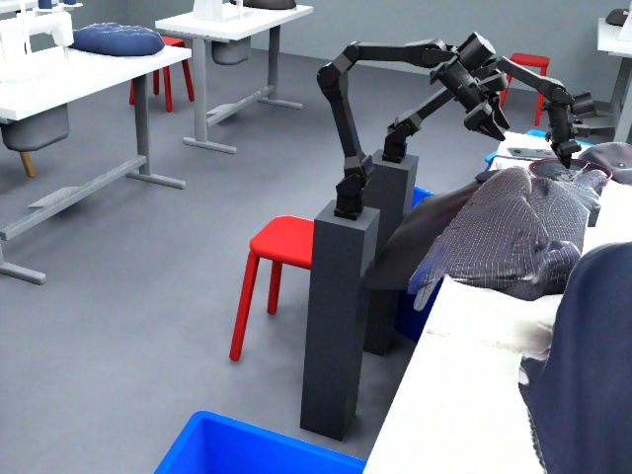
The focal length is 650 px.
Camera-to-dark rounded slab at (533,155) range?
About 2.22 m.
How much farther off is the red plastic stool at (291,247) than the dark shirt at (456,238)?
About 0.55 m.
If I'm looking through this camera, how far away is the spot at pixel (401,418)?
About 1.08 m.
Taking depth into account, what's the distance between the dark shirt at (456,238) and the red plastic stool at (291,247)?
About 0.69 m.
